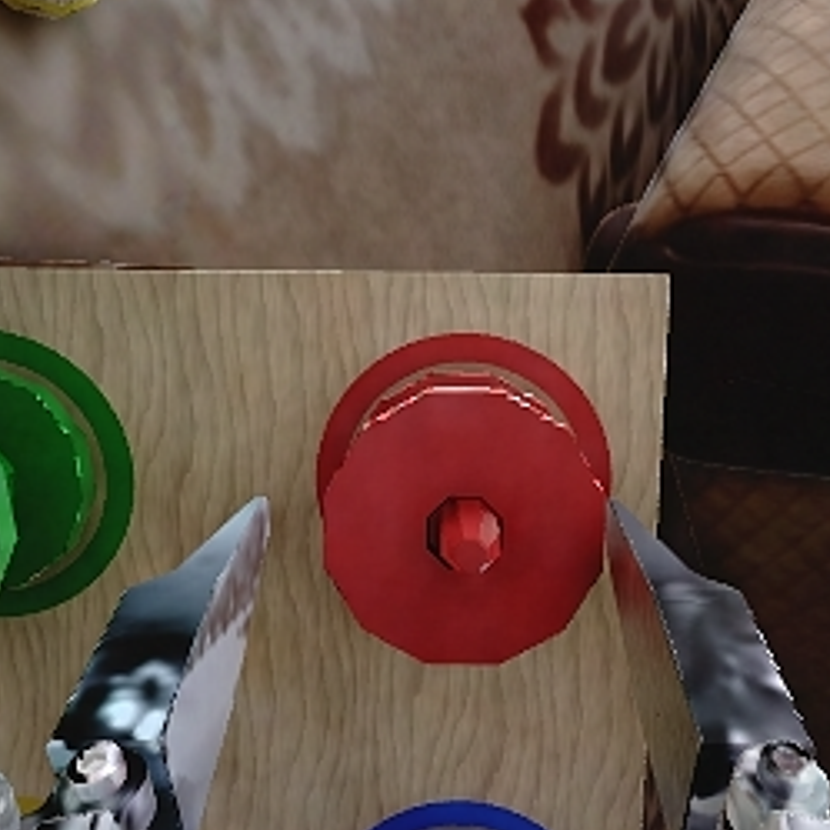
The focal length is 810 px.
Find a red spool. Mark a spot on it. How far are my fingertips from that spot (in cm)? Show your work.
Where the fingertips would meet: at (436, 500), depth ≈ 14.7 cm
Red spool: at (421, 598), depth ≈ 13.4 cm
Ahead = object depth - fingertip depth = 13.4 - 14.7 = -1.3 cm
Right of the fingertips ≈ -0.2 cm
Down from the fingertips ≈ 1.5 cm
Distance = √(ahead² + right² + down²) = √((-1.3)² + (-0.2)² + 1.5²) = 2.0 cm
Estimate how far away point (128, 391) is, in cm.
16.7
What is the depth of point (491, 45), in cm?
43.2
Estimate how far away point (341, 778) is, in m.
0.181
